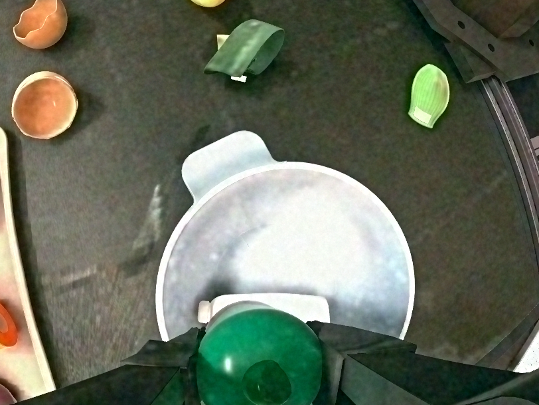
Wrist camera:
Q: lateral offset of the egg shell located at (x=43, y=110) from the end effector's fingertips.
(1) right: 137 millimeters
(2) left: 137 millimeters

2

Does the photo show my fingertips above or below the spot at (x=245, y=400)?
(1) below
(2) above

2

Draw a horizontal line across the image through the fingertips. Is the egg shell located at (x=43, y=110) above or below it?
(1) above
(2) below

1

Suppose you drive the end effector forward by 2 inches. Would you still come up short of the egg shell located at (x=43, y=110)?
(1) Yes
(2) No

1

